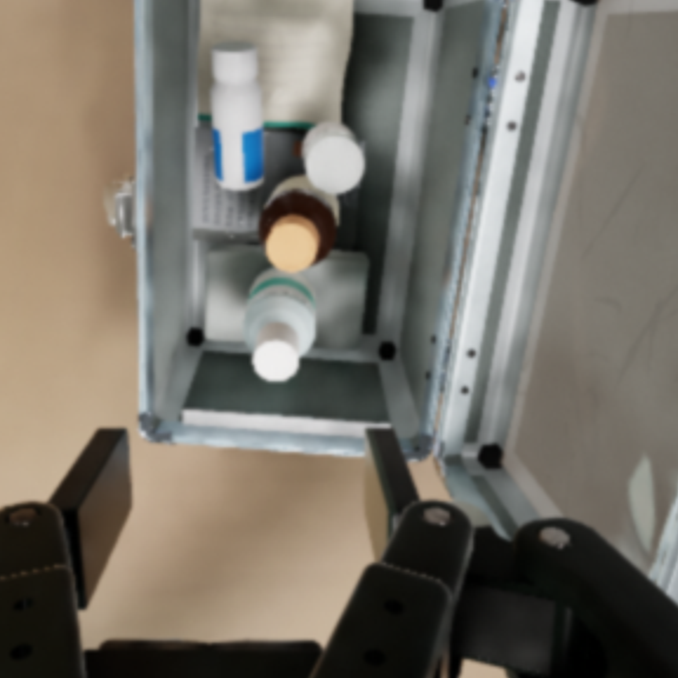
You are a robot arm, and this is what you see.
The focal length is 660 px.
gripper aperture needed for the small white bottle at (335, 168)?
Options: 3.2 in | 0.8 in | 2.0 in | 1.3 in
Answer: 1.3 in
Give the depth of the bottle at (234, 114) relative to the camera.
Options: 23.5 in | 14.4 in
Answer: 14.4 in
